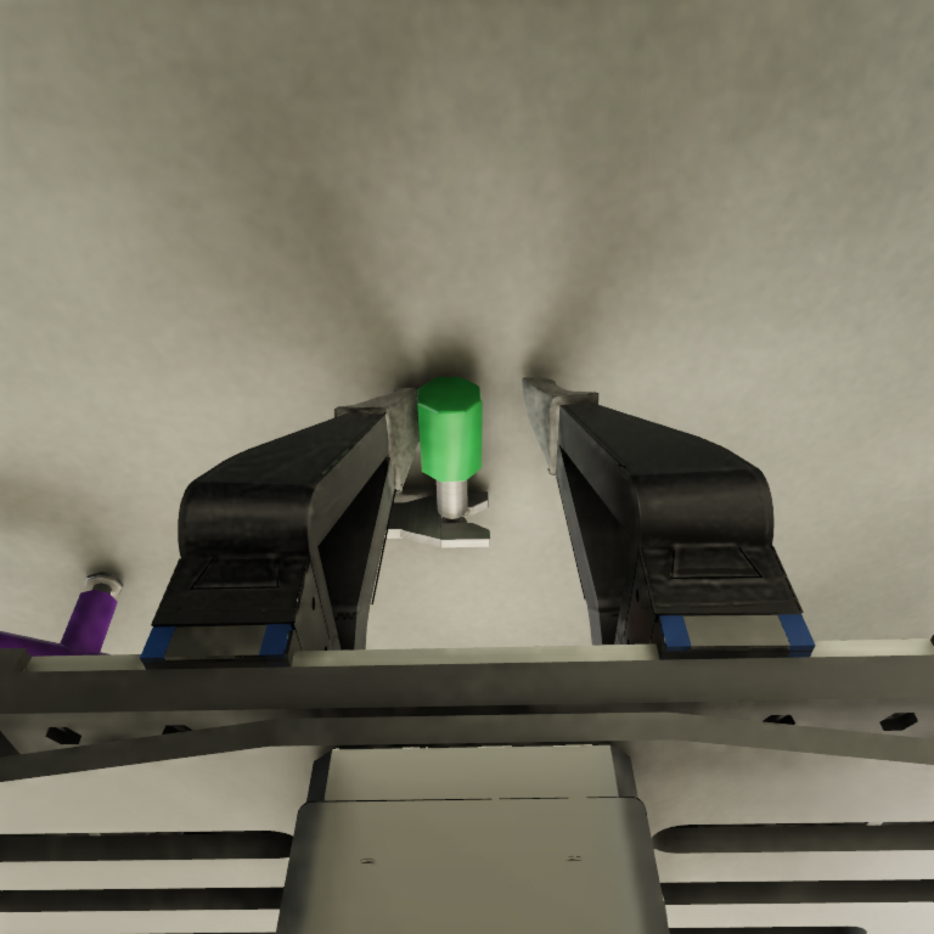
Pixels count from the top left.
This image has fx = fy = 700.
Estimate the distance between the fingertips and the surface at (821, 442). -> 10 centimeters
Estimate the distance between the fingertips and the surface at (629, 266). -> 5 centimeters
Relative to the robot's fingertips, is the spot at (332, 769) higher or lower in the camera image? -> lower
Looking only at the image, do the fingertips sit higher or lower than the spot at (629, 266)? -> lower
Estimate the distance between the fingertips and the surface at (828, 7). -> 10 centimeters
